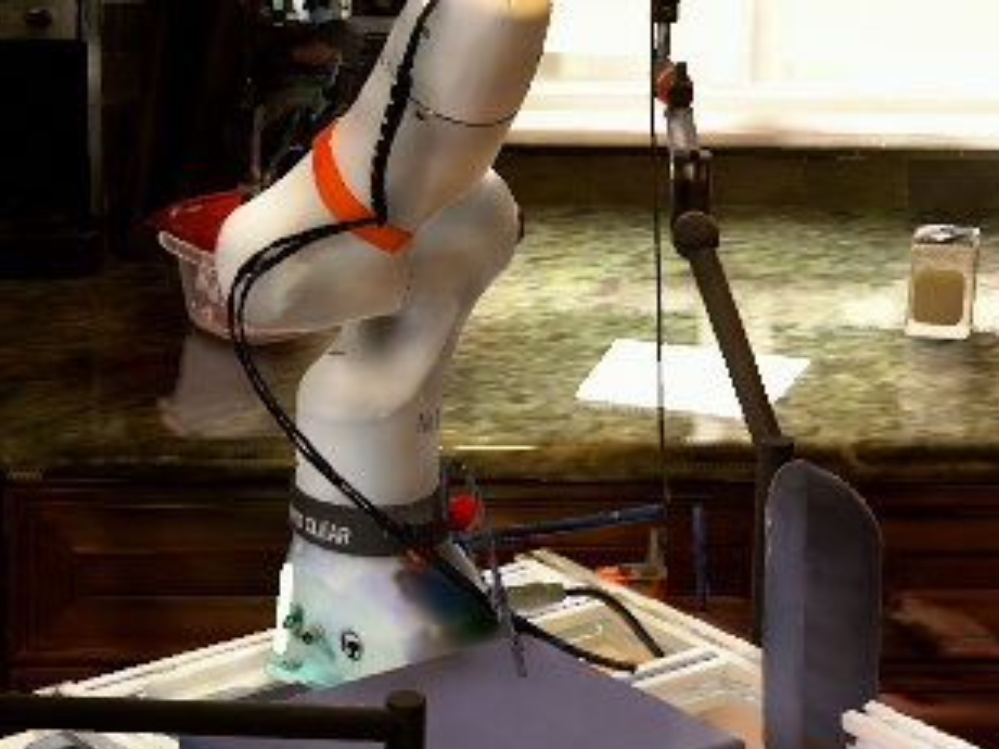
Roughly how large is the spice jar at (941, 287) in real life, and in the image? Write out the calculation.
Physical size ≈ 10.1 cm
Opposite edges: (937, 338), (947, 225)
Size in the image = √((947 - 937)² + (338 - 225)²) = 113 px
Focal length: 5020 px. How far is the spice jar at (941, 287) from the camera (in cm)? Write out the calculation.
Depth = focal length · physical size / size in the image = 5020 · 10.1 / 113 = 448.7 cm
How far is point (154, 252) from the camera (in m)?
4.548
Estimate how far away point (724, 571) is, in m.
4.240
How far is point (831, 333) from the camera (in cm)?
443.2
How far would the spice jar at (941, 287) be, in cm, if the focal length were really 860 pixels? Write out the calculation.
Depth = focal length · physical size / size in the image = 860 · 10.1 / 113 = 76.9 cm
